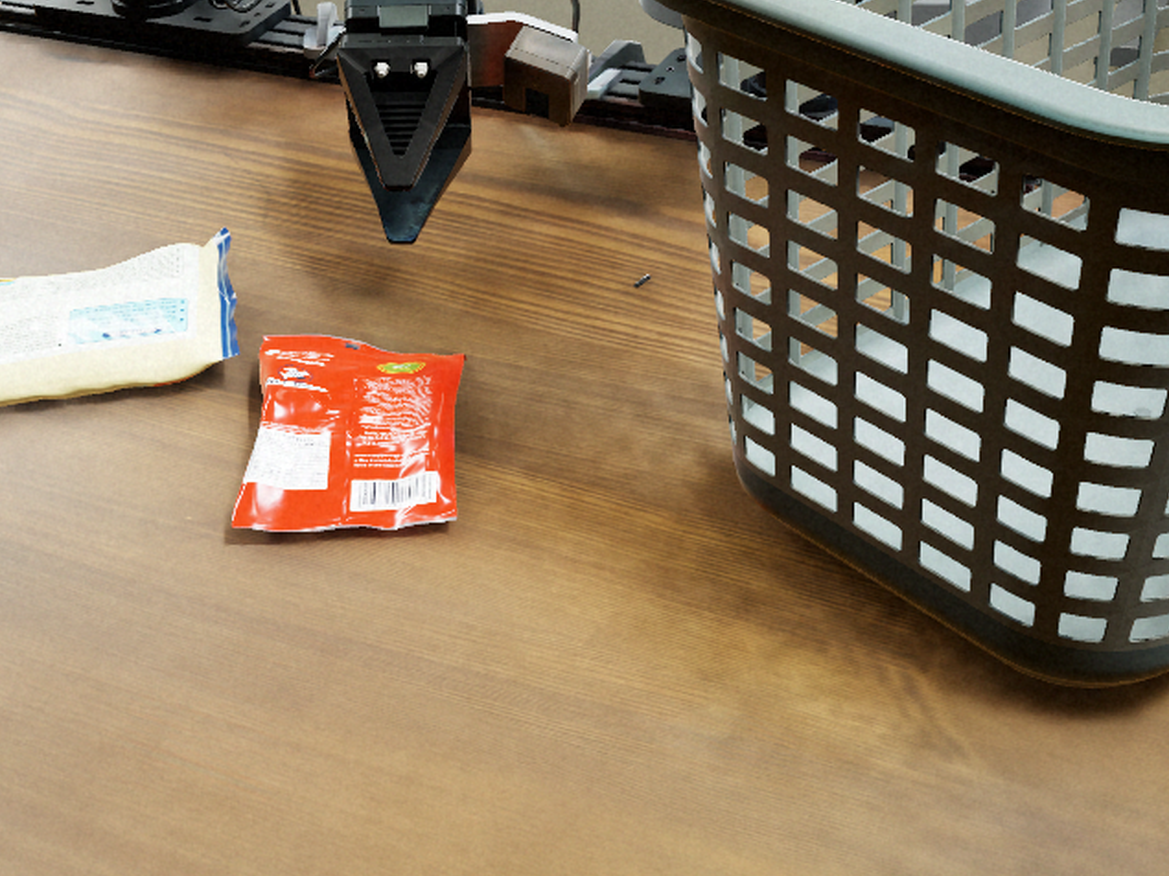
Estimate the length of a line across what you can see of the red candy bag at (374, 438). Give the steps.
Real span ≈ 9.6 cm
Opposite edges: (259, 430), (454, 444)
Span in pixels = sqrt((454 - 259)^2 + (444 - 430)^2) = 196 px
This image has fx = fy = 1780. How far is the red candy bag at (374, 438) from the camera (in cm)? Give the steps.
Distance = focal length * real span / span in pixels = 1780 * 9.6 / 196 = 87.2 cm
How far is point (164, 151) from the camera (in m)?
1.200
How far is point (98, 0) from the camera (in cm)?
134.5
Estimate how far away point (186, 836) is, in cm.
71.3
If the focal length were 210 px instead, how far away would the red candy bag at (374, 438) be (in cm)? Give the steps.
Distance = focal length * real span / span in pixels = 210 * 9.6 / 196 = 10.3 cm
